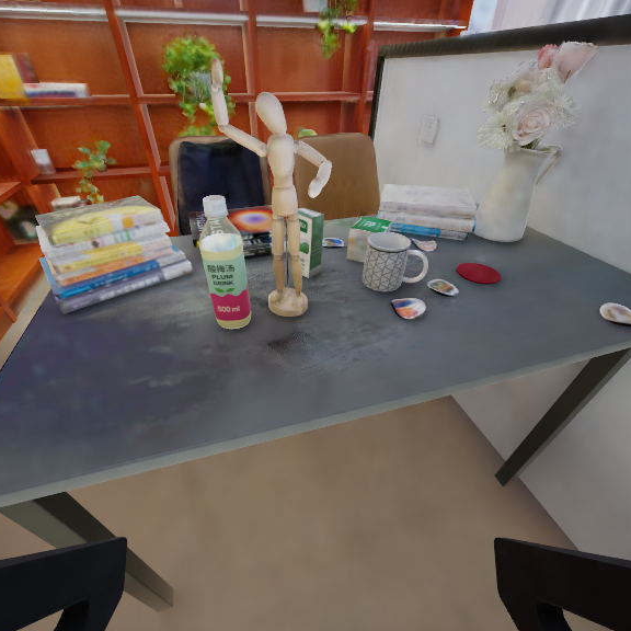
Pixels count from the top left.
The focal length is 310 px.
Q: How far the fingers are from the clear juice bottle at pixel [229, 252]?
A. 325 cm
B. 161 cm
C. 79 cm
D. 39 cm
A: D
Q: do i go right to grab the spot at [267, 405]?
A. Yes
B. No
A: B
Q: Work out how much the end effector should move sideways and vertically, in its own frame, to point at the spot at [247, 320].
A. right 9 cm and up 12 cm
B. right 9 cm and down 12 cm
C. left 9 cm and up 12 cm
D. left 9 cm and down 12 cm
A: C
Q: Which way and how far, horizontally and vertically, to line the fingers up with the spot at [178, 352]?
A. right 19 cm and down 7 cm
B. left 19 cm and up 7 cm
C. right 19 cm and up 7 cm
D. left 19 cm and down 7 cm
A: B
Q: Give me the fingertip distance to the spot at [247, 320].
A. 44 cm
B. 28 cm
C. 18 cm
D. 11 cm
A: A
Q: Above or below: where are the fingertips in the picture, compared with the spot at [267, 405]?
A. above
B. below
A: B
